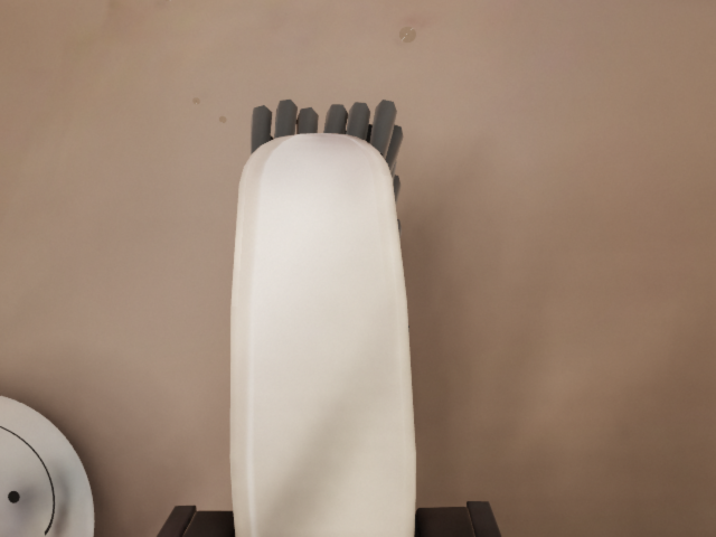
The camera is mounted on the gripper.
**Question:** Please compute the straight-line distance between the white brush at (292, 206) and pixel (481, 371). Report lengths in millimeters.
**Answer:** 137 millimeters or so.

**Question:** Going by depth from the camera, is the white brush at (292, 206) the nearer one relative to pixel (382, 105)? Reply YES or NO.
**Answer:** YES

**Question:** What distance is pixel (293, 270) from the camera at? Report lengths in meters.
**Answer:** About 0.155 meters.

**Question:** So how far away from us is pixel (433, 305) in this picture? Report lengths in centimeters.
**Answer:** Depth: 27.5 centimeters.

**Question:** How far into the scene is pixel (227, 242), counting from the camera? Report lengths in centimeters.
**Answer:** That's 27.8 centimeters.

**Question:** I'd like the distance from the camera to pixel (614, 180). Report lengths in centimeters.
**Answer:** Estimated at 27.8 centimeters.

